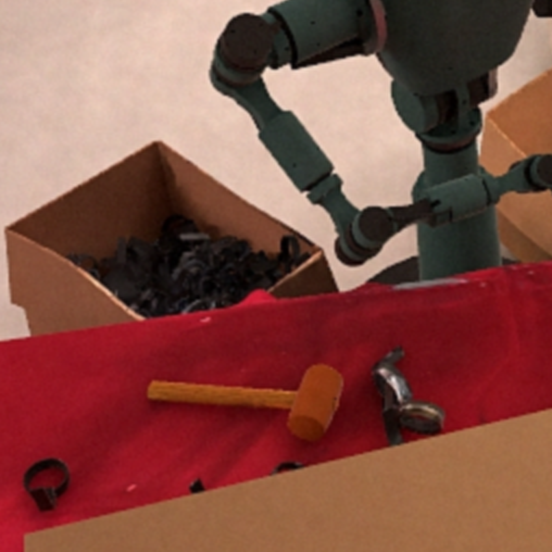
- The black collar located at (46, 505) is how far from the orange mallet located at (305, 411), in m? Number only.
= 0.41
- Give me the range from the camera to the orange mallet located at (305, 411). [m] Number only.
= 2.07
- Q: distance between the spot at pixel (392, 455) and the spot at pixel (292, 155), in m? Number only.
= 0.68
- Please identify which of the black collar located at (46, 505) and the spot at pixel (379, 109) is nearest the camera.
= black collar located at (46, 505)
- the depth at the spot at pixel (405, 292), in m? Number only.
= 2.32
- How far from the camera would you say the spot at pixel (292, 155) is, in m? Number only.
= 2.08
